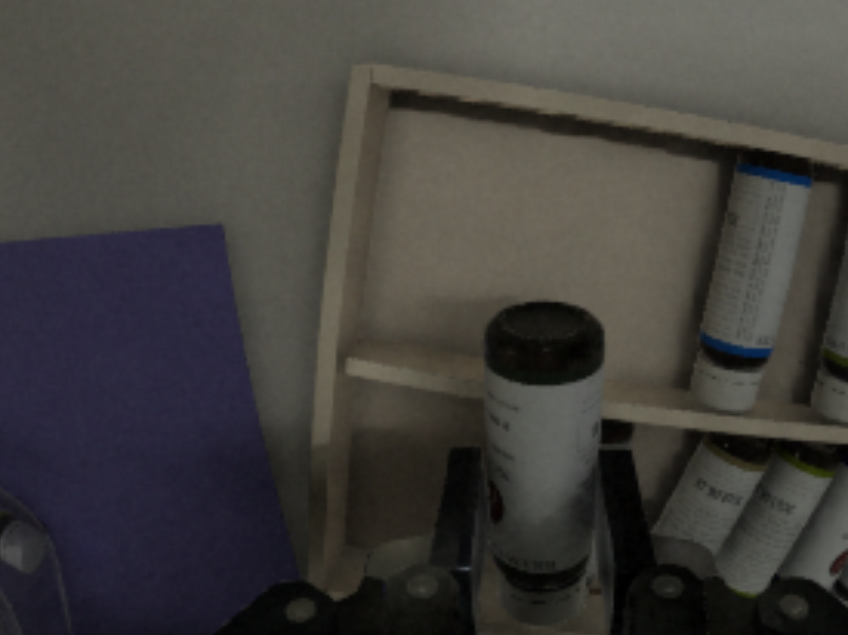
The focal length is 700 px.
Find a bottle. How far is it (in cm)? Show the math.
Location: (550, 442)
Endpoints: (487, 445), (598, 445)
Span in the image = 598 - 487 = 111 px
Physical span: about 2.2 cm
Distance = focal length * physical span / span in the image = 700 * 2.2 / 111 = 13.9 cm
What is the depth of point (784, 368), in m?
0.22
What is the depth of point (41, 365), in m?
0.23
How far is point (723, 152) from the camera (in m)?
0.21
